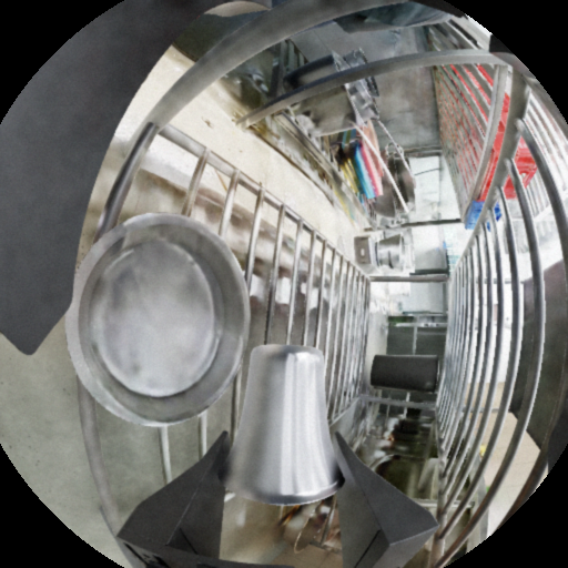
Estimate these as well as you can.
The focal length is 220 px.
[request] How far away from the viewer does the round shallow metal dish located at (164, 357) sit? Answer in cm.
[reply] 25.9 cm
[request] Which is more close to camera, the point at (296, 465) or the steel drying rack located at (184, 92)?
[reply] the point at (296, 465)
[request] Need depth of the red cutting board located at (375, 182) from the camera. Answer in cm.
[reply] 80.9 cm
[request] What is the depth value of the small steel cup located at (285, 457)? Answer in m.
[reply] 0.070 m
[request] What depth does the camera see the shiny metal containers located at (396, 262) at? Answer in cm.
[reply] 126.5 cm
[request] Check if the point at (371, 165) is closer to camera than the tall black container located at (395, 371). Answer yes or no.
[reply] yes
